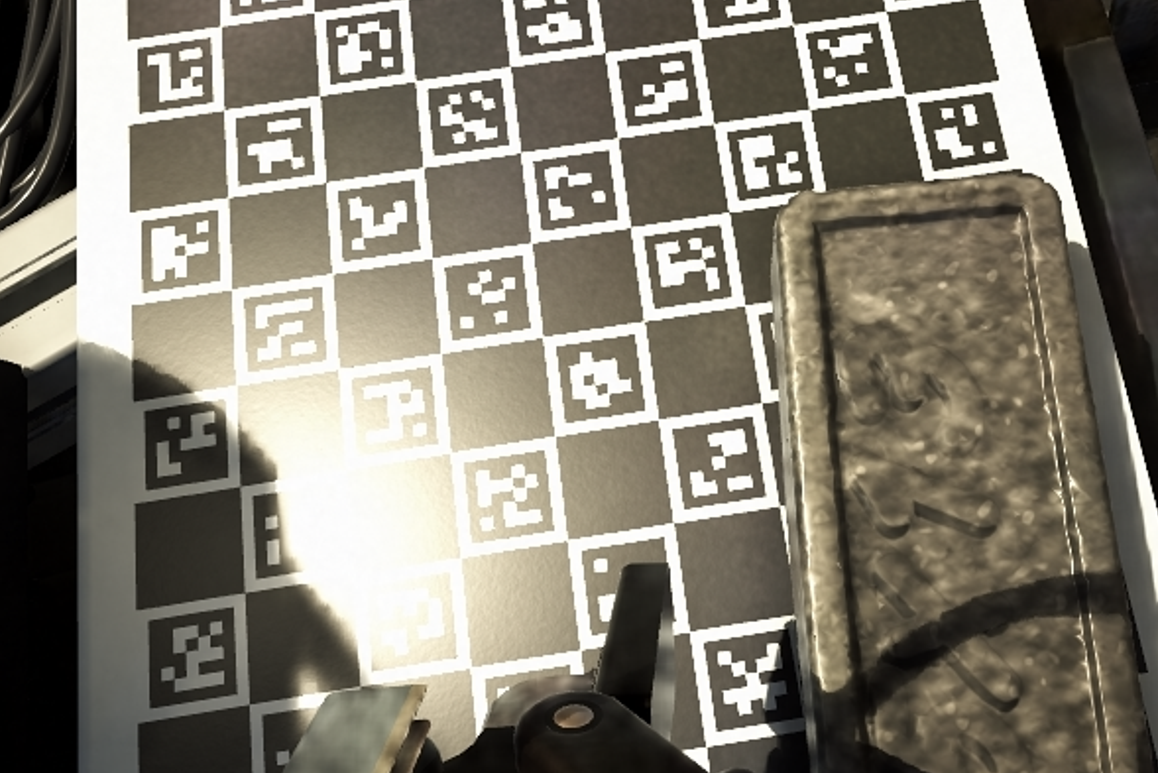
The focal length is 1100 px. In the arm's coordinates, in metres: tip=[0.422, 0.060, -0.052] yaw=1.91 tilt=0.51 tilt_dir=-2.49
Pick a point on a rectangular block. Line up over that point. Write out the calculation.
Rectangular block: pixel (1009, 528)
Where the gripper would land: (935, 585)
Error right in the image ≈ 0.012 m
Error up in the image ≈ 0.010 m
Image right, in the arm's axes = (cos(yaw), sin(yaw)) = (cos(1.91), sin(1.91)) = (-0.333, 0.943)
Image up, in the arm's axes = (-sin(yaw), cos(yaw)) = (-0.943, -0.333)
Move = error right * image right + error up * image up = 0.012 * (-0.333, 0.943) + 0.010 * (-0.943, -0.333) = (-0.013, 0.008) m
Target = tip + move = (0.422, 0.060) + (-0.013, 0.008) = (0.409, 0.068) m
Distance to move = sqrt((-0.013)^2 + 0.008^2) = 0.015 m
Lined up already (within 0.02 m)? 0.015 < 0.02, so yes
